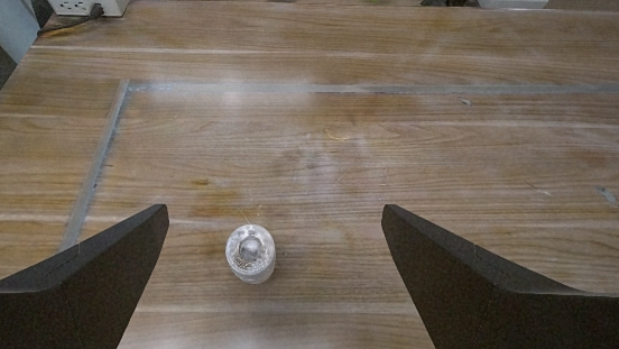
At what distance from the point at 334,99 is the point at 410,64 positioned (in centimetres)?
18.7

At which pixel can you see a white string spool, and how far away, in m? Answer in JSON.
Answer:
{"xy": [250, 241], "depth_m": 0.283}

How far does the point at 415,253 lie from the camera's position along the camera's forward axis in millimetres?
99

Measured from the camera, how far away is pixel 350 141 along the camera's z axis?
47.2cm

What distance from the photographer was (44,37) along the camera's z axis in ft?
1.58

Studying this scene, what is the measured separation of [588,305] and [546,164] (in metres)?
0.56

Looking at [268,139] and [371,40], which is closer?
[268,139]

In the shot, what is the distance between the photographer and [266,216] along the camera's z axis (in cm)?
39.5

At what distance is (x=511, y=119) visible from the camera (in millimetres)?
541

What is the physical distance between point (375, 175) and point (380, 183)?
0.01 meters

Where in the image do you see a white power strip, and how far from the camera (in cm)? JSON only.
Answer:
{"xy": [66, 3], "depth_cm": 49.4}

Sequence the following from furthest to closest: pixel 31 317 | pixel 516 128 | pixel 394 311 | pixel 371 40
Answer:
pixel 371 40 → pixel 516 128 → pixel 394 311 → pixel 31 317

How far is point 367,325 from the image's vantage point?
357mm

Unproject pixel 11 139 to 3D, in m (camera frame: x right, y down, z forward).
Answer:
(-0.472, -0.055, 0.383)

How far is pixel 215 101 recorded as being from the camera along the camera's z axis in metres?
0.47

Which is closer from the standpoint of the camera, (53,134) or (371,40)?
(53,134)

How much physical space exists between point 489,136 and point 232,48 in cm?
49.0

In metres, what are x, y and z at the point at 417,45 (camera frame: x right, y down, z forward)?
(0.219, -0.273, 0.606)

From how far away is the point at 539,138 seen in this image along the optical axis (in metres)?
0.53
